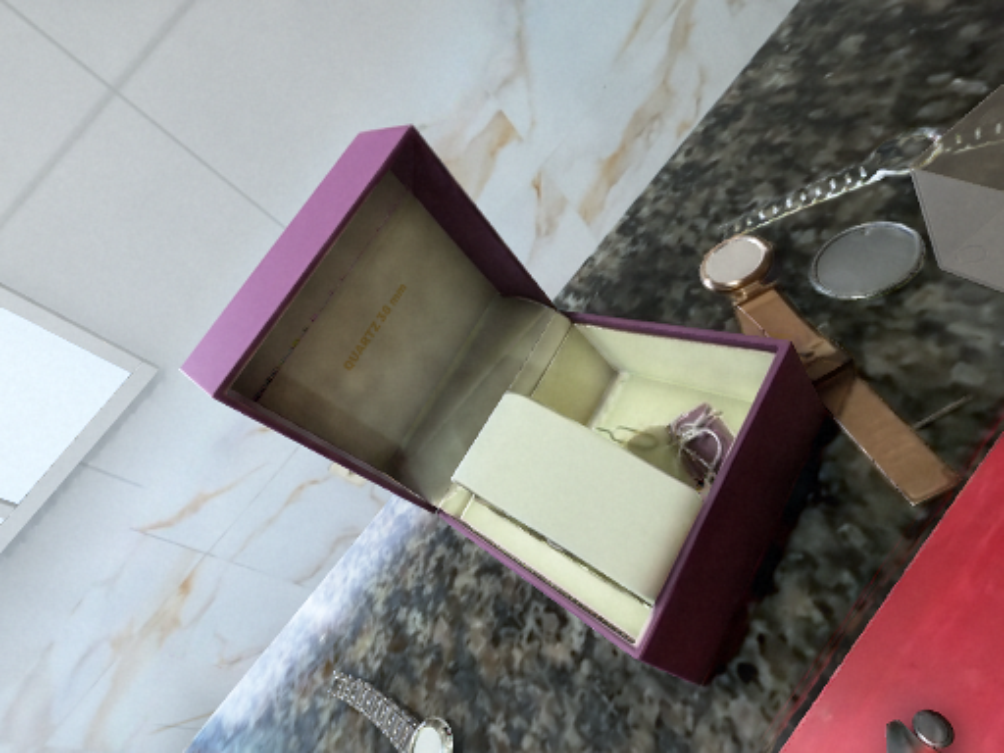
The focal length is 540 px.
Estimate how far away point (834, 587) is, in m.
0.174
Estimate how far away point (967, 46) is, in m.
0.251
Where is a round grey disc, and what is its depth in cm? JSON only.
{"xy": [869, 271], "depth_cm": 22.1}
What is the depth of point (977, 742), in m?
0.123
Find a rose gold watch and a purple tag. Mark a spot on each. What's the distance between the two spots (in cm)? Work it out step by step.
Rose gold watch: at (879, 444), depth ≈ 18.5 cm
Purple tag: at (699, 434), depth ≈ 22.0 cm
Offset in the image plane ≈ 4.9 cm
Depth offset = 22.0 − 18.5 = 3.5 cm
Total distance = √(offset in the image plane² + depth offset²) = √(4.9² + 3.5²) = 6.0 cm
